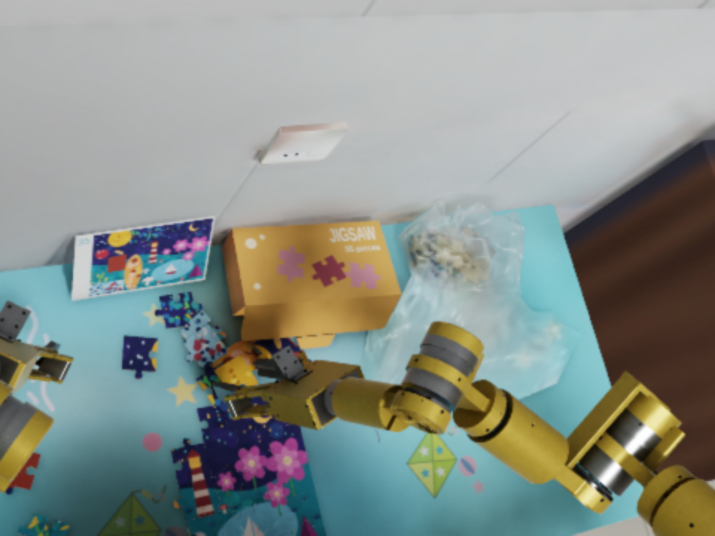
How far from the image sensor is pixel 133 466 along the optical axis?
1368 millimetres

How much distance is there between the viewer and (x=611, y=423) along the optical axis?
4.004 feet

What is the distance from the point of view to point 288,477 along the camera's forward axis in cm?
143.4

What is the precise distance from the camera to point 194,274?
146.8 centimetres

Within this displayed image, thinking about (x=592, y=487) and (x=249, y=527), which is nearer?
(x=592, y=487)

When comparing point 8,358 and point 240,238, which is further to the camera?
point 240,238

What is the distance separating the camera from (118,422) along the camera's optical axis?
138.0 cm

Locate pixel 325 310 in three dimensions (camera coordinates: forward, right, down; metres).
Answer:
(1.486, -0.044, 0.058)

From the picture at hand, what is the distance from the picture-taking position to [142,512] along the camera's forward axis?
1.354 metres

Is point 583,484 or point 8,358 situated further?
point 583,484

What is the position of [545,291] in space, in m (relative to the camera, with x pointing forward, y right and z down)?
(1.688, 0.296, 0.036)

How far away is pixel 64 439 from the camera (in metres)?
1.349

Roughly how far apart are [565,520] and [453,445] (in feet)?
0.665

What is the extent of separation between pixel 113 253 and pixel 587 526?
785 millimetres

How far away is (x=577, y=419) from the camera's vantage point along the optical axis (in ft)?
5.352

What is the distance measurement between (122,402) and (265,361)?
0.189 meters

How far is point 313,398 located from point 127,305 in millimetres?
346

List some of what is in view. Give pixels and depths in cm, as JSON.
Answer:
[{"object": "picture card", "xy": [154, 264], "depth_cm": 141.9}, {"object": "wall socket", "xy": [312, 139], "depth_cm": 120.5}, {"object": "yellow cardboard box", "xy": [273, 264], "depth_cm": 146.4}]
